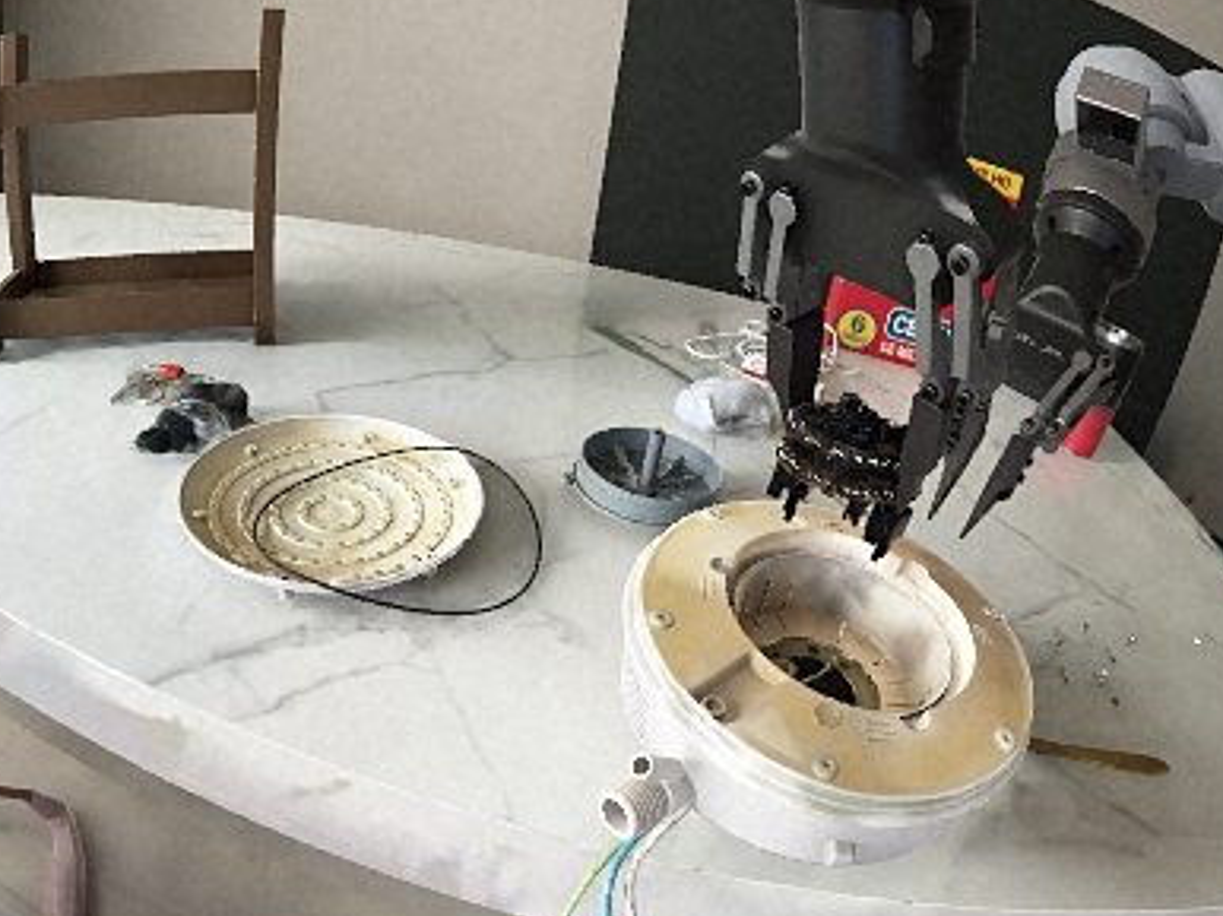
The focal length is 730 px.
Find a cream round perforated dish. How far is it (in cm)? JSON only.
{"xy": [369, 511], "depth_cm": 47.3}
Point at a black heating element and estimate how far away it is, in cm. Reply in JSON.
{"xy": [812, 458], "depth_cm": 25.7}
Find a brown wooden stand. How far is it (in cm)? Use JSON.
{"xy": [175, 283], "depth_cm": 77.8}
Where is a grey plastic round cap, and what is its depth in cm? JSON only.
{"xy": [689, 477], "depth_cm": 54.4}
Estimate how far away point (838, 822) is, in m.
0.208
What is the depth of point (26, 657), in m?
0.357
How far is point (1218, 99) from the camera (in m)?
0.271
